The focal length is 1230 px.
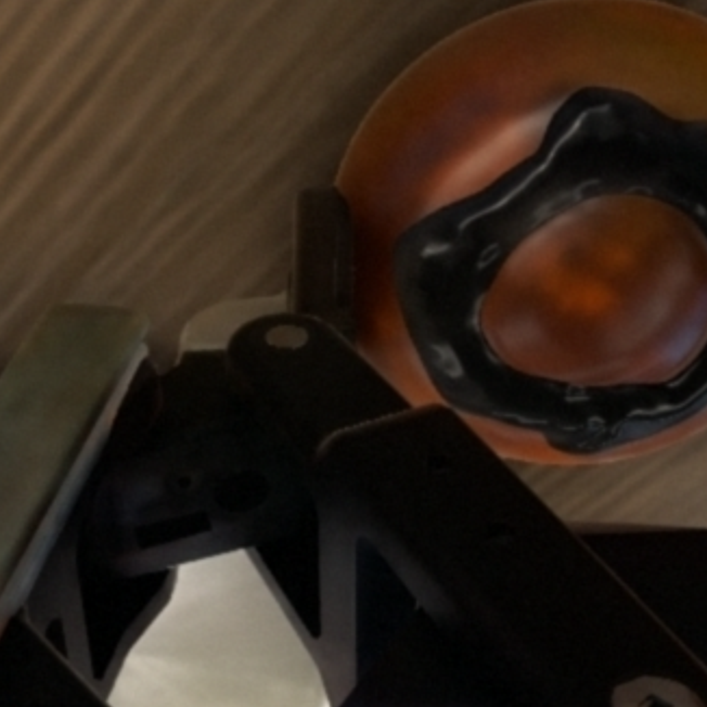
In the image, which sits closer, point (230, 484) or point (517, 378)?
point (230, 484)

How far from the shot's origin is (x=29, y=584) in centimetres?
9.2

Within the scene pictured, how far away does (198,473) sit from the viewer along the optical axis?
0.120m

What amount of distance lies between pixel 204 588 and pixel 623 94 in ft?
0.400

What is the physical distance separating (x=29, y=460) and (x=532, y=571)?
0.041 meters

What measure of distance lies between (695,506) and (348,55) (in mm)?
101

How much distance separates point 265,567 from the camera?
128 mm

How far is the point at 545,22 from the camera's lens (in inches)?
5.71

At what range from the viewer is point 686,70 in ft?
0.467

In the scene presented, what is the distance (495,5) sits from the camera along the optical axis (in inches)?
6.61

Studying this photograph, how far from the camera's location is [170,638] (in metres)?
0.227

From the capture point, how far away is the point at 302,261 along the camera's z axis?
0.142 meters

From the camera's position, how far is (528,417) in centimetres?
16.0

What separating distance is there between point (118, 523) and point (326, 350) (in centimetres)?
2.6

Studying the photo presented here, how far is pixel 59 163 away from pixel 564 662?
0.403 ft

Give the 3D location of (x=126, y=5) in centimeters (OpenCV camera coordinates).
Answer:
(-3.1, -4.7, 16.7)

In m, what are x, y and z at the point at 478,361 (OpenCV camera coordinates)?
(0.016, 0.001, 0.156)

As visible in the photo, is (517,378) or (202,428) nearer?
(202,428)

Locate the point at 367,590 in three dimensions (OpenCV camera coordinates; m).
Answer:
(0.001, 0.020, 0.105)

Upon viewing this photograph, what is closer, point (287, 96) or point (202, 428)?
point (202, 428)

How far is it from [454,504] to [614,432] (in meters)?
0.073
